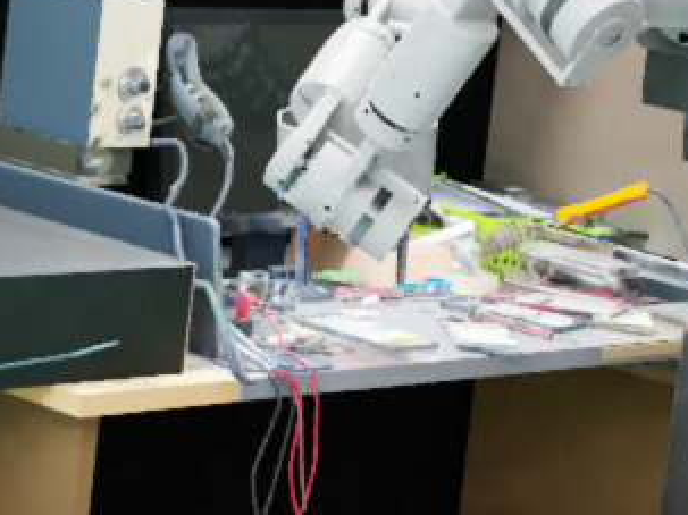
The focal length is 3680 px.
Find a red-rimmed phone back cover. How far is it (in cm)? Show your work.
Position in the image: (584, 309)
Edge pixels: (486, 293), (626, 314)
Size in pixels = √((626 - 486)² + (314 - 293)²) = 142 px
Physical size ≈ 16.8 cm
Depth = focal length · physical size / size in pixels = 3680 · 16.8 / 142 = 435.4 cm
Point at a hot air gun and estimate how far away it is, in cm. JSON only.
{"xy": [196, 94], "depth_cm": 385.9}
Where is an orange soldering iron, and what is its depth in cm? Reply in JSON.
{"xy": [614, 200], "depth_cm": 421.8}
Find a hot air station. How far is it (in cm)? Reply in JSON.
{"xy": [96, 39], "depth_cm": 379.6}
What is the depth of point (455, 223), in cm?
428.6
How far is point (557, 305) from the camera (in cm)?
419.3
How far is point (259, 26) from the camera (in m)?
4.067
